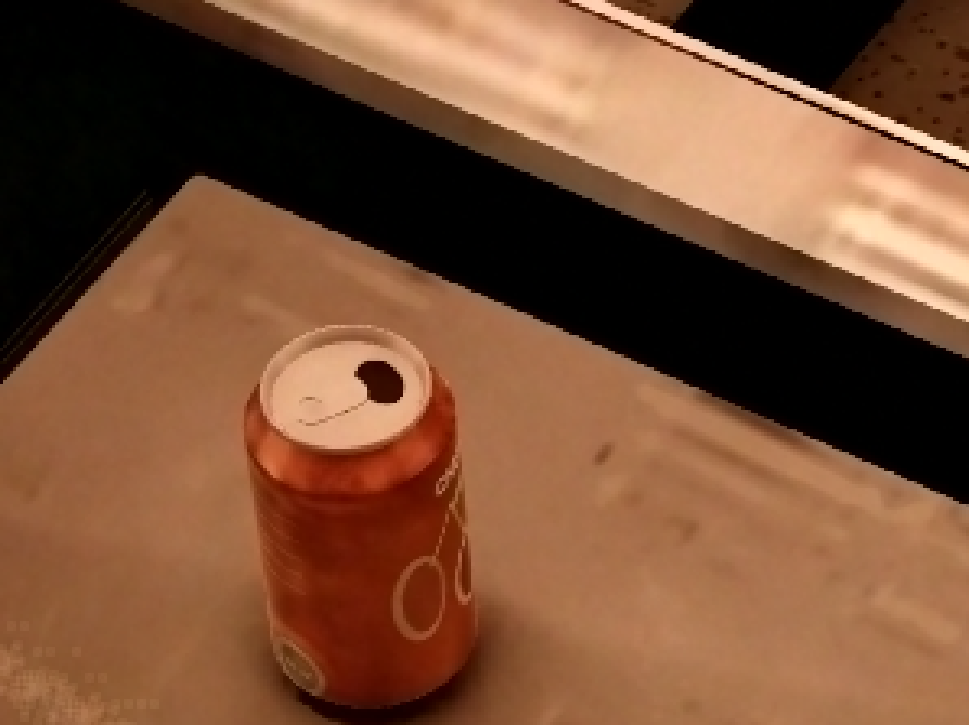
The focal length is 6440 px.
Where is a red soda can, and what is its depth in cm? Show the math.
Location: (375, 502)
Endpoints: (339, 325), (380, 708)
Span in pixels = √((380 − 339)² + (708 − 325)²) = 385 px
Actual span ≈ 12.8 cm
Depth = focal length × actual span ÷ span in pixels = 6440 × 12.8 ÷ 385 = 214.1 cm
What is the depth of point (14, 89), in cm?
256.2
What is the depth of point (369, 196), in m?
2.477
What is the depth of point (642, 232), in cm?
239.6
